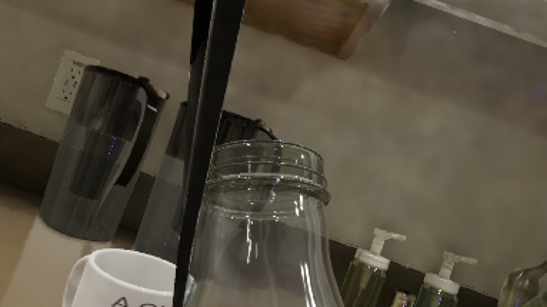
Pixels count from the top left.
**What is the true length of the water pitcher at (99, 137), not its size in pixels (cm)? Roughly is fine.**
25 cm

